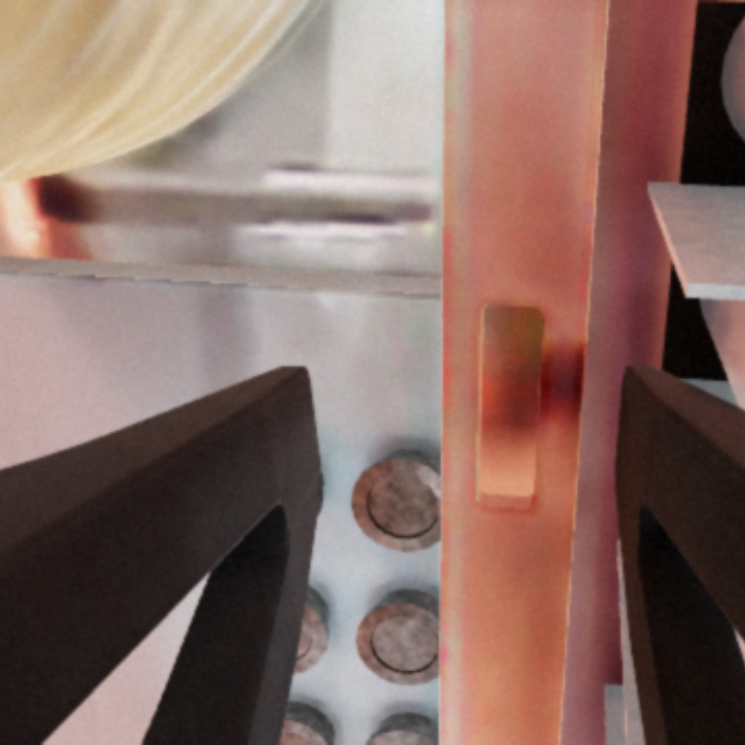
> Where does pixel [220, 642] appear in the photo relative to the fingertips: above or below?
below
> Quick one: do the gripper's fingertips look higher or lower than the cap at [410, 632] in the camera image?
higher
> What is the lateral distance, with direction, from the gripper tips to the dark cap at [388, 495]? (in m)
left: 0.022 m
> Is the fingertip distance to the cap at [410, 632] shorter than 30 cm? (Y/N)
Y
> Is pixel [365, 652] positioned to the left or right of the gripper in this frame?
left
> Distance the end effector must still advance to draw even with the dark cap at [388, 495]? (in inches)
roughly 3.3 in
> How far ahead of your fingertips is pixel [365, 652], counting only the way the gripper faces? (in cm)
roughly 7.6 cm
